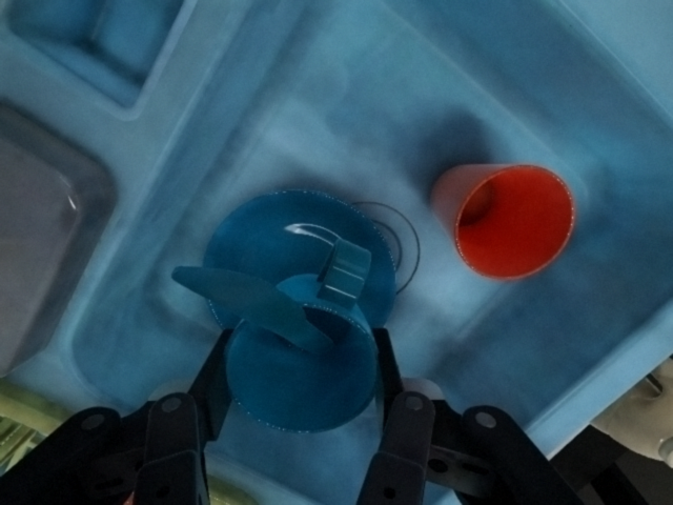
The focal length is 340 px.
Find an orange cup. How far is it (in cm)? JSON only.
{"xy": [487, 235], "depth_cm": 15.6}
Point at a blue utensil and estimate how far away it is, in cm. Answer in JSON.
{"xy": [269, 308], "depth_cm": 10.8}
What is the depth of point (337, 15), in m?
0.14
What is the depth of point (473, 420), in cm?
9.1
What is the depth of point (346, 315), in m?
0.12
